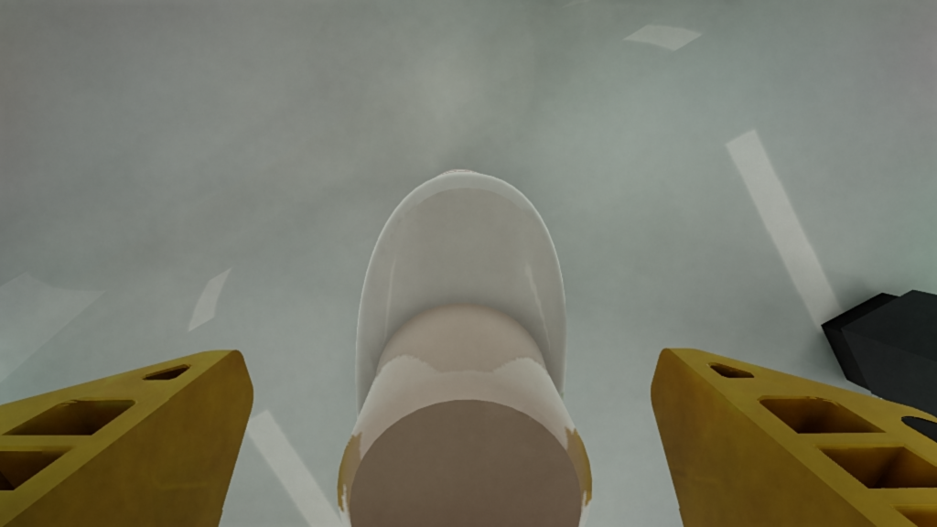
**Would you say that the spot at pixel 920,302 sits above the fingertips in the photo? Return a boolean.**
true

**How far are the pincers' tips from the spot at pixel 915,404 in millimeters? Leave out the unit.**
266

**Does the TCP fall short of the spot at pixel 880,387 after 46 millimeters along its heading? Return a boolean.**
true

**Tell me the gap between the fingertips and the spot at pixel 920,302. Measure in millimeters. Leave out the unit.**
277

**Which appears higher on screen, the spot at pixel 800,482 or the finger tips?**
the finger tips

